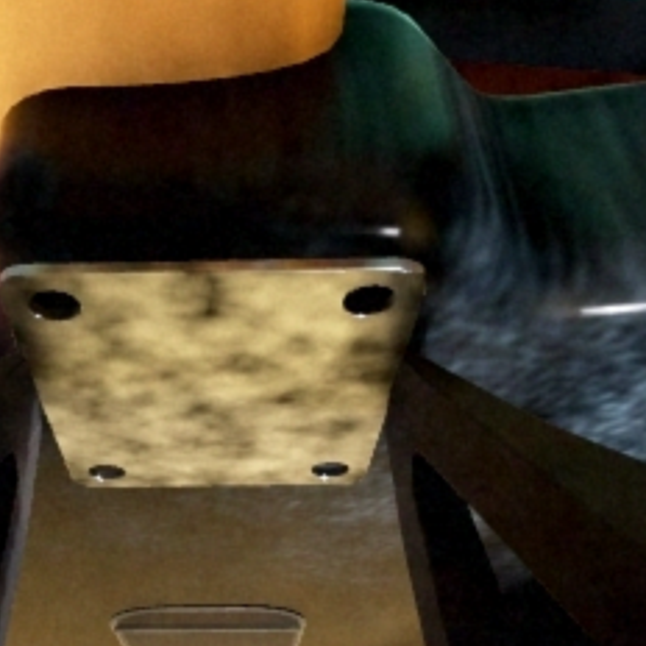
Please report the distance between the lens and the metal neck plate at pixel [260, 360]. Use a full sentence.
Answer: The distance between the lens and the metal neck plate at pixel [260, 360] is 11.0 centimetres.
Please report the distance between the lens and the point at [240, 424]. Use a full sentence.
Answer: The distance between the lens and the point at [240, 424] is 12.6 centimetres.
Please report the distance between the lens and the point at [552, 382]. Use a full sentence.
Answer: The distance between the lens and the point at [552, 382] is 12.7 centimetres.
